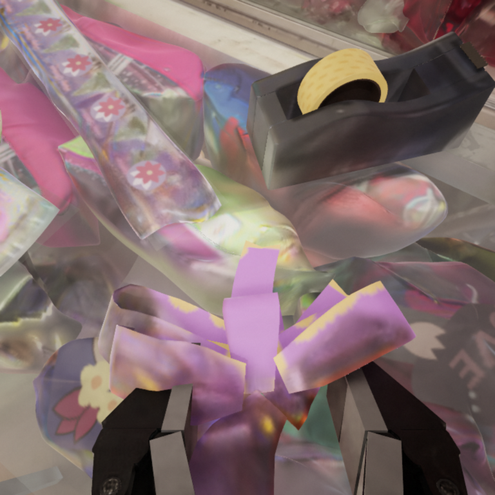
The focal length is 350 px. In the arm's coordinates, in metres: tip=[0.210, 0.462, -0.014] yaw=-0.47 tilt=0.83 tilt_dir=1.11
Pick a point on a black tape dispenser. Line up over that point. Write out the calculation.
Black tape dispenser: at (368, 137)
Where the gripper would land: (261, 380)
Error right in the picture ≈ 0.066 m
Error up in the picture ≈ 0.139 m
Picture right, in the arm's axes = (cos(yaw), sin(yaw)) = (cos(-0.47), sin(-0.47)) = (0.892, -0.453)
Picture up, in the arm's axes = (-sin(yaw), cos(yaw)) = (0.453, 0.892)
Move = error right × picture right + error up × picture up = 0.066 × (0.892, -0.453) + 0.139 × (0.453, 0.892) = (0.122, 0.094) m
Goal = tip + move = (0.210, 0.462) + (0.122, 0.094) = (0.332, 0.556) m
Distance to move = √(0.122² + 0.094²) = 0.154 m
Lined up before moving (within 0.02 m)? 0.154 ≥ 0.02, so no
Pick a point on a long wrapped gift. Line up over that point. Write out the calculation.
Long wrapped gift: at (42, 42)
Where the gripper would land: (261, 380)
Error right in the picture ≈ -0.173 m
Error up in the picture ≈ 0.252 m
Picture right, in the arm's axes = (cos(yaw), sin(yaw)) = (cos(-0.47), sin(-0.47)) = (0.892, -0.453)
Picture up, in the arm's axes = (-sin(yaw), cos(yaw)) = (0.453, 0.892)
Move = error right × picture right + error up × picture up = -0.173 × (0.892, -0.453) + 0.252 × (0.453, 0.892) = (-0.040, 0.303) m
Goal = tip + move = (0.210, 0.462) + (-0.040, 0.303) = (0.170, 0.765) m
Distance to move = √((-0.040)² + 0.303²) = 0.306 m
Lined up before moving (within 0.02 m)? 0.306 ≥ 0.02, so no
